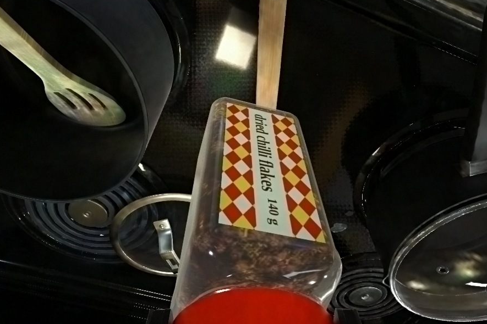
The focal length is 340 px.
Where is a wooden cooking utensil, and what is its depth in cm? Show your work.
Location: (271, 68)
Opposite edges: (258, 34), (283, 36)
Size in the image = sqrt((283 - 258)^2 + (36 - 34)^2) = 25 px
Physical size ≈ 2.4 cm
Distance from the camera = focal length * physical size / size in the image = 340 * 2.4 / 25 = 32.6 cm
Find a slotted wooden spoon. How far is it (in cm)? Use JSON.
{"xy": [65, 79], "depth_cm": 27.8}
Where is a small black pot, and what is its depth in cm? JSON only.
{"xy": [406, 187], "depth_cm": 35.7}
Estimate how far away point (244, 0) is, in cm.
31.5
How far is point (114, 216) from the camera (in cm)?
45.9
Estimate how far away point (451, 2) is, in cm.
50.4
